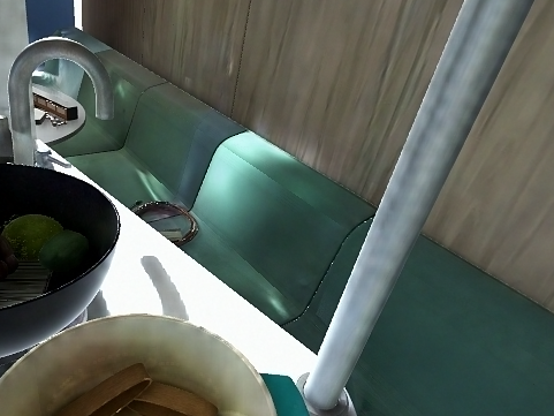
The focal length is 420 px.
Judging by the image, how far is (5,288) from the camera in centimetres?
27.4

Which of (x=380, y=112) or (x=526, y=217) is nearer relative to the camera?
(x=526, y=217)

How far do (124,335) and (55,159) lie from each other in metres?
0.258

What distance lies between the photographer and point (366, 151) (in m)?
1.554

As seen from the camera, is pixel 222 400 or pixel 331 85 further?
pixel 331 85

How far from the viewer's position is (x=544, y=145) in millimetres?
1154

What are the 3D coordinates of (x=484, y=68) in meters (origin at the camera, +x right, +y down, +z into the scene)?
(0.085, -0.057, 0.183)

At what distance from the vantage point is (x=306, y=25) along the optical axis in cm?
166.5

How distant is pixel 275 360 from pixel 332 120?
1.411 metres

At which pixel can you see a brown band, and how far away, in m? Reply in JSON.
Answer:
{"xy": [96, 406], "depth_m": 0.209}

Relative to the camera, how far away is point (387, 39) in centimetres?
142.9

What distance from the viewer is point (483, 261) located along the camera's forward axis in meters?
1.311

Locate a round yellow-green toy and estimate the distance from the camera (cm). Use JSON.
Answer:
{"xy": [51, 235], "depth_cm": 29.8}

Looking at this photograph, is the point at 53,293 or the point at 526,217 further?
the point at 526,217

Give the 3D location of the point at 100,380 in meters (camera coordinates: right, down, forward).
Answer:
(-0.101, 0.099, 0.229)

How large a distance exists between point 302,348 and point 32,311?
211 millimetres

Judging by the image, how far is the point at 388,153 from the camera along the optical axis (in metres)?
1.490

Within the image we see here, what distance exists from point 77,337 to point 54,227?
0.430 ft

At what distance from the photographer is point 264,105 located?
191.6 centimetres
